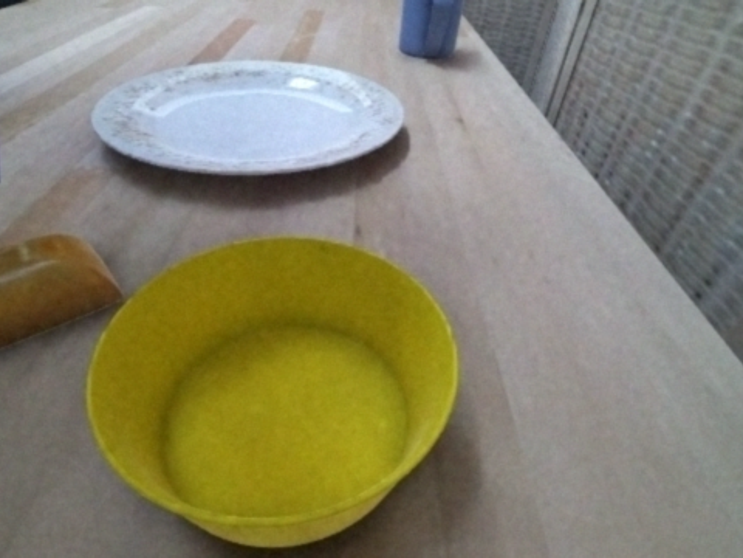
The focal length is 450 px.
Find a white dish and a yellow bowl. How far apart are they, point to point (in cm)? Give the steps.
White dish: pixel (174, 129), depth: about 36.8 cm
Yellow bowl: pixel (262, 423), depth: about 17.0 cm
Difference in the image plane: about 21.1 cm
Depth difference = 36.8 - 17.0 = 19.8 cm
Straight-line distance = sqrt(difference in the image plane^2 + depth difference^2) = sqrt(21.1^2 + 19.8^2) = 28.9 cm
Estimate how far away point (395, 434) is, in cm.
17.0
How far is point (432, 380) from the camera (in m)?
0.156
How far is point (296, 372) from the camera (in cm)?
18.9
